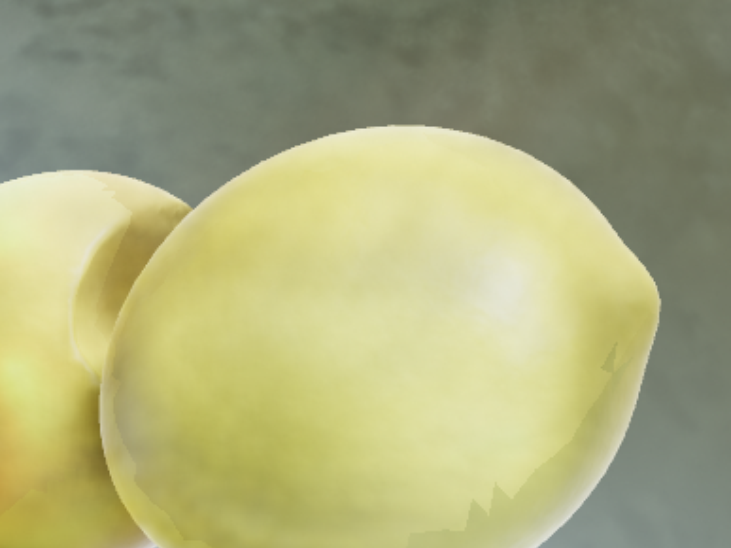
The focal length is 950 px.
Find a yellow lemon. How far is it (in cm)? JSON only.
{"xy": [448, 344], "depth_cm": 9.5}
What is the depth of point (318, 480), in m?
0.091
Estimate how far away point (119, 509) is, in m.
0.122
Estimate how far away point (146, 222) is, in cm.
13.7
